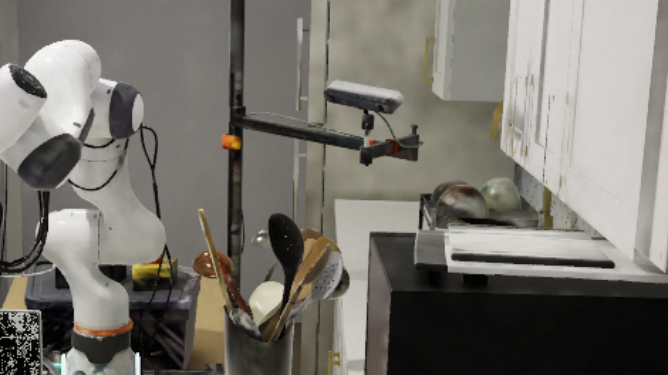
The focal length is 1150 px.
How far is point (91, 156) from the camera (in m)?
2.17
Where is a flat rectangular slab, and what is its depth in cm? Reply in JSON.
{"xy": [549, 240], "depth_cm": 158.5}
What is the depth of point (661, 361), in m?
1.41
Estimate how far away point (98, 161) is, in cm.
217.6
